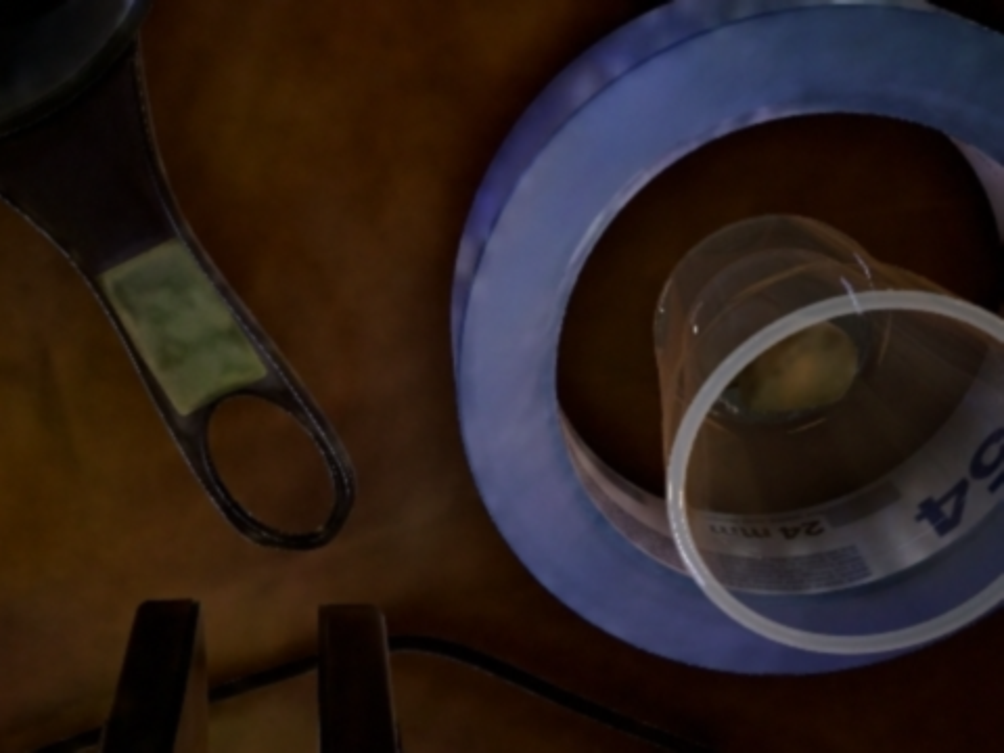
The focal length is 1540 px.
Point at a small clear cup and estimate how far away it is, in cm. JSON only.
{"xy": [797, 513], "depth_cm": 23.4}
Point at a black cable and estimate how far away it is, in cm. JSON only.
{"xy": [563, 695], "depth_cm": 27.8}
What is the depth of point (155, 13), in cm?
24.2
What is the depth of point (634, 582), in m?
0.246
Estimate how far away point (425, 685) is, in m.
0.288
